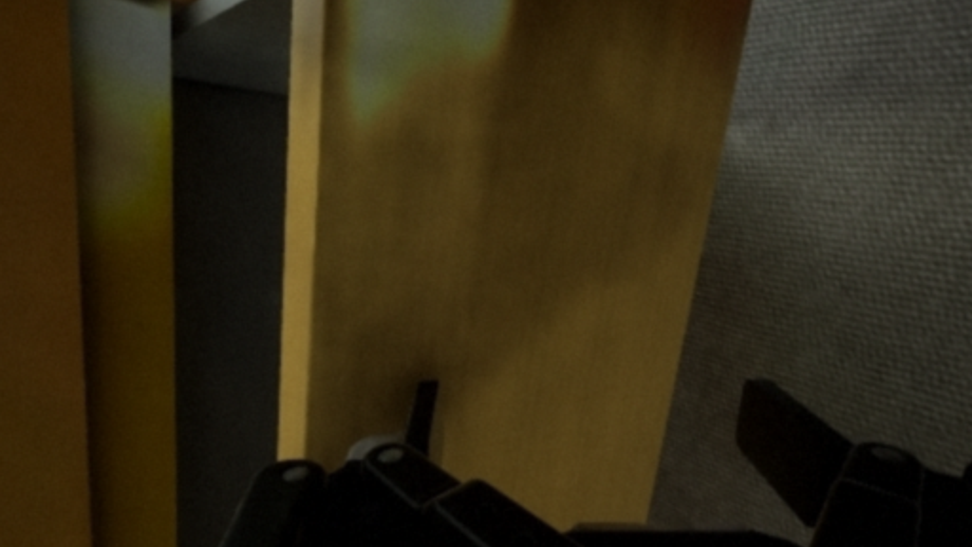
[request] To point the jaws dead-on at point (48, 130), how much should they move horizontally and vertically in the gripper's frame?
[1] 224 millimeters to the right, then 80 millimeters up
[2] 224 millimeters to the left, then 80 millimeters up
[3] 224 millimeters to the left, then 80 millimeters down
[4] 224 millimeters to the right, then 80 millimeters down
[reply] 2
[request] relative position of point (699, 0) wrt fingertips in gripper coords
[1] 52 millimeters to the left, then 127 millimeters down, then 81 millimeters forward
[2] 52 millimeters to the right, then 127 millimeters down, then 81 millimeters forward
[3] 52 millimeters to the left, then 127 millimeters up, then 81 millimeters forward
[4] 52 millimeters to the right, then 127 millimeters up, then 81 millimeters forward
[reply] 4
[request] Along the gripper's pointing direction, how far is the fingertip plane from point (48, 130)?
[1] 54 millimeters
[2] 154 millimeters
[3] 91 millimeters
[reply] 3
